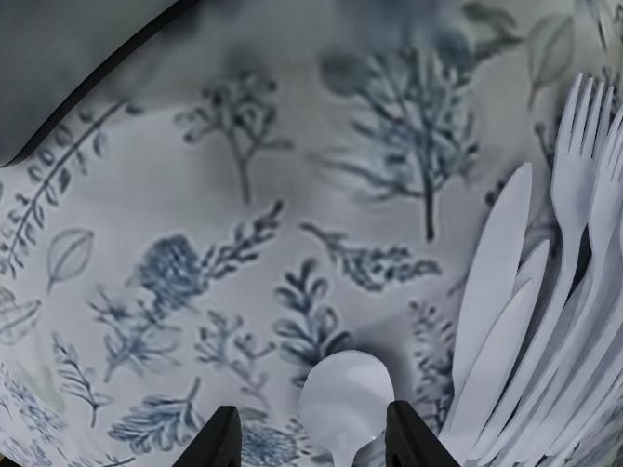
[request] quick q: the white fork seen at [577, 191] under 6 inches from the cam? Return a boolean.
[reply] True
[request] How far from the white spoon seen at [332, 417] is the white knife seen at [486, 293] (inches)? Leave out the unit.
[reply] 2.7
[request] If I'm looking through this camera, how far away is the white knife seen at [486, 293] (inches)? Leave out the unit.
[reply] 4.0
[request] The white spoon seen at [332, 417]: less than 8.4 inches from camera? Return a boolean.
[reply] True
